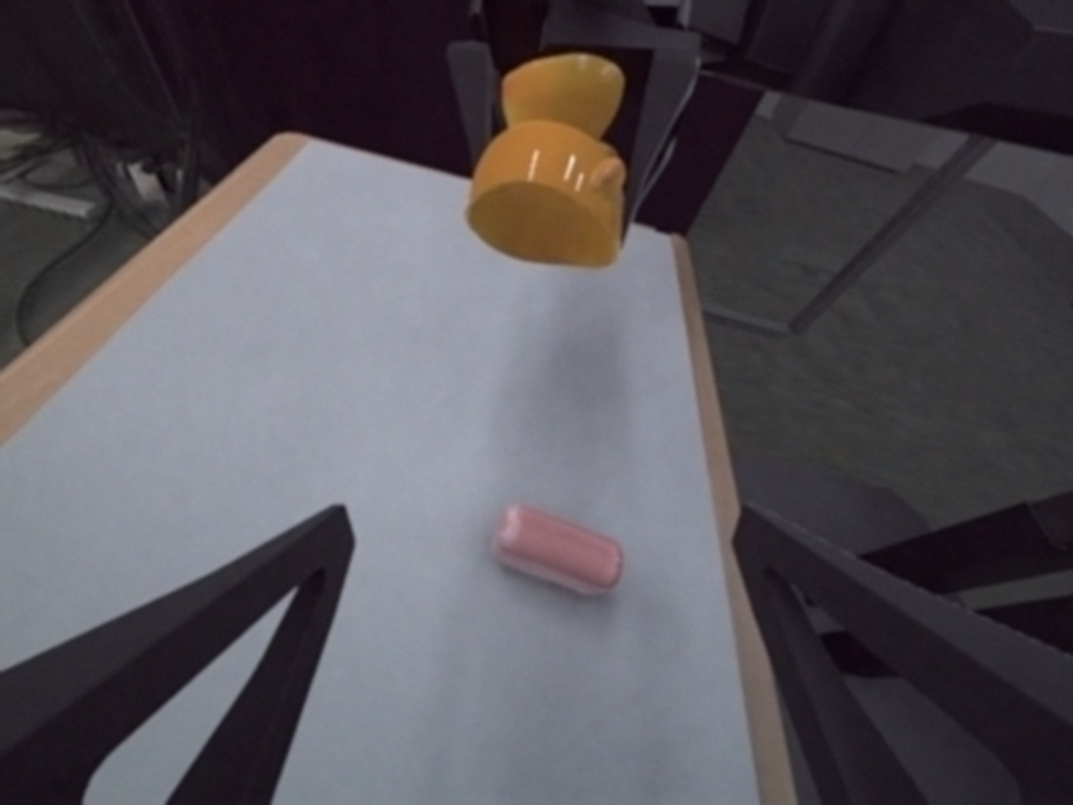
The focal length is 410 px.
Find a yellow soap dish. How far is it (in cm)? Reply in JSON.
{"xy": [530, 202], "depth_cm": 23.6}
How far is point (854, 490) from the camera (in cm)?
86.9
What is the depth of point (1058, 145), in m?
0.328
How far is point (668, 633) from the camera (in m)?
0.281
